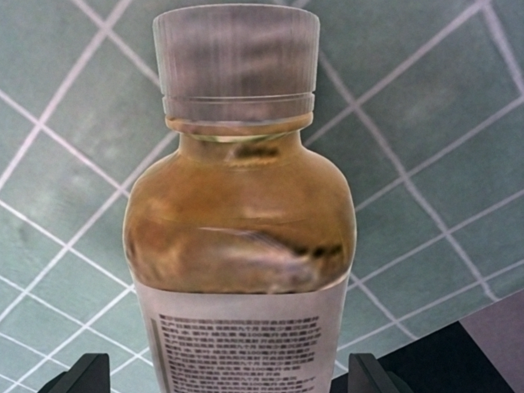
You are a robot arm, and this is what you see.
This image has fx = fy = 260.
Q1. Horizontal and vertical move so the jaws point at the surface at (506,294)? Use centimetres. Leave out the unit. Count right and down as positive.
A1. [14.6, -0.8]

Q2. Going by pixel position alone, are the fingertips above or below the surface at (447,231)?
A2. below

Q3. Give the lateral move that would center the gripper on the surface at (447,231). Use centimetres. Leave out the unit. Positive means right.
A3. 10.0

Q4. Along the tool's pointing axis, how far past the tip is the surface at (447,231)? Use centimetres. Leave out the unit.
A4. 2.5

